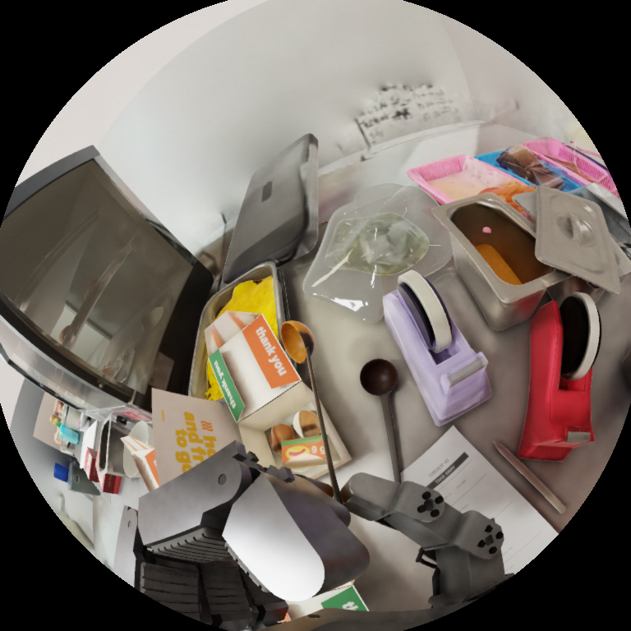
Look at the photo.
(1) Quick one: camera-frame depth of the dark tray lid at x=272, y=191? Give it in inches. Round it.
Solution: Roughly 23 in.
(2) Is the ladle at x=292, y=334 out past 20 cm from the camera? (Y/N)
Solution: Y.
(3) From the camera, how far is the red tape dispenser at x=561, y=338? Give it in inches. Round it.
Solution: Roughly 5 in.
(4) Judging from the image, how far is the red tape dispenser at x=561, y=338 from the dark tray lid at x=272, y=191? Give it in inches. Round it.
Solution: Roughly 27 in.
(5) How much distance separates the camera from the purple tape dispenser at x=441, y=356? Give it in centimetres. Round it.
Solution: Roughly 23 cm.
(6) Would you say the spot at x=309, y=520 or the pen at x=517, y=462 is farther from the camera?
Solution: The pen at x=517, y=462.
